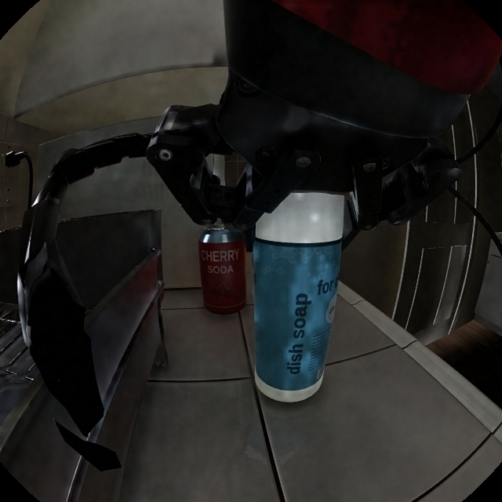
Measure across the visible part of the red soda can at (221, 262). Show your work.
True size ~ 13.1 cm
Edges: (220, 224), (223, 314)
Apparent size = sqrt((223 - 220)**2 + (314 - 224)**2) = 90 px
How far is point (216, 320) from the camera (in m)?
0.30
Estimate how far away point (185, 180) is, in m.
0.08
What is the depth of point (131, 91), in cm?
26.4
